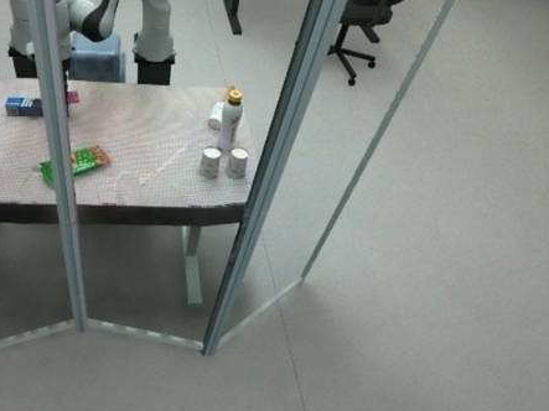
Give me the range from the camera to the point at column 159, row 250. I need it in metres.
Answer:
2.05m
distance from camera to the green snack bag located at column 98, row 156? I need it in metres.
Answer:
1.34m
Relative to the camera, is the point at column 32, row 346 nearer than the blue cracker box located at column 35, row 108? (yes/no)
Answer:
No
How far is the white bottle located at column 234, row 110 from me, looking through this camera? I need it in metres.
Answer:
1.41m
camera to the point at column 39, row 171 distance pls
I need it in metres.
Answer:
1.27m
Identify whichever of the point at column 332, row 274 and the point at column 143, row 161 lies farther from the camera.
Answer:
The point at column 332, row 274
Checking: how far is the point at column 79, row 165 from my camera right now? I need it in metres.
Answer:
1.30m
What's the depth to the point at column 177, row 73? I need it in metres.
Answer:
3.04m
